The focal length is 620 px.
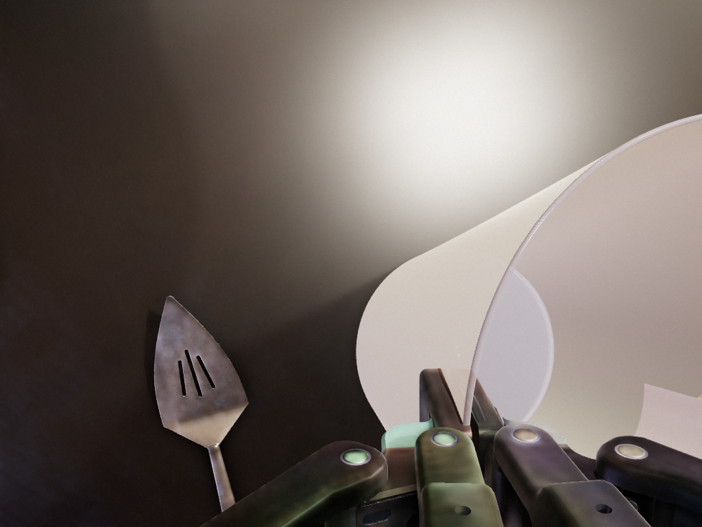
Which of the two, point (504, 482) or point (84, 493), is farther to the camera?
point (84, 493)

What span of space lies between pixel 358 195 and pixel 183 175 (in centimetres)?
13.1

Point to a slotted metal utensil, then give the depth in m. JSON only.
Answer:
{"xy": [200, 411], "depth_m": 0.450}

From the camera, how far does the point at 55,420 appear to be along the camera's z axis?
439 millimetres

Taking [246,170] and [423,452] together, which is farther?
[246,170]

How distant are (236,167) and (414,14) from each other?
183mm

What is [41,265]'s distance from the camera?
1.433 ft

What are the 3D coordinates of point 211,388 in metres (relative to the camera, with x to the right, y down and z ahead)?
(-0.101, 0.090, 0.445)

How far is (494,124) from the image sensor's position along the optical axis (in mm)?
488

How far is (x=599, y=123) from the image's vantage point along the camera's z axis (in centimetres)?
50.1

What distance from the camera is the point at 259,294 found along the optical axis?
0.460 m

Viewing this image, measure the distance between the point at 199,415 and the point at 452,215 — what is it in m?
0.244

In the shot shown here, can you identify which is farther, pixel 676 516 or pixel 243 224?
pixel 243 224

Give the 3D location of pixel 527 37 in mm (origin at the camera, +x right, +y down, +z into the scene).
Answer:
(141, -180, 492)

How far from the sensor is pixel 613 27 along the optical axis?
50.3cm

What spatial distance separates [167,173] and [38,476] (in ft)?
0.768

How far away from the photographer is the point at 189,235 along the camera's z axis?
17.81 inches

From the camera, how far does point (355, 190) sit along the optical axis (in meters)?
0.471
